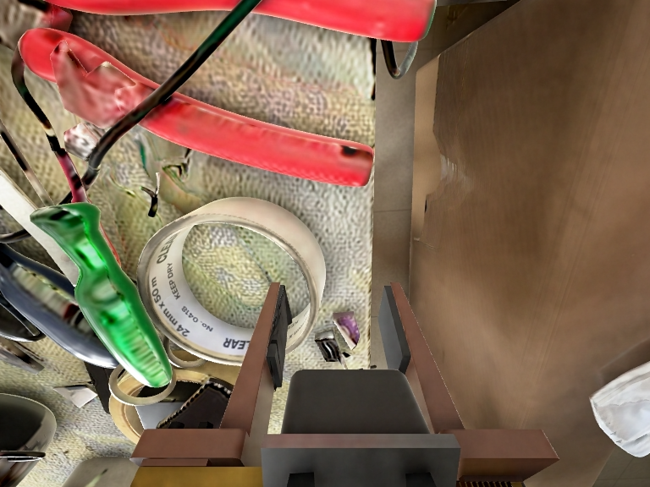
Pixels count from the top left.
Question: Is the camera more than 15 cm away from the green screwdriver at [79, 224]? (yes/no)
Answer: No

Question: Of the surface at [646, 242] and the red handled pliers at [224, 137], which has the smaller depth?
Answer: The red handled pliers at [224, 137]

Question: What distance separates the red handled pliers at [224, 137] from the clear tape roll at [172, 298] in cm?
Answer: 9.7 cm

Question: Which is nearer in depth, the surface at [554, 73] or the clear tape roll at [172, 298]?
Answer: The clear tape roll at [172, 298]

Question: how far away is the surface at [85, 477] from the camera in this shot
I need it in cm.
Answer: 20.7 cm

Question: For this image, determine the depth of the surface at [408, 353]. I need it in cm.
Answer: 9.1 cm

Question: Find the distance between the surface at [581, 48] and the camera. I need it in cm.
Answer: 27.6 cm

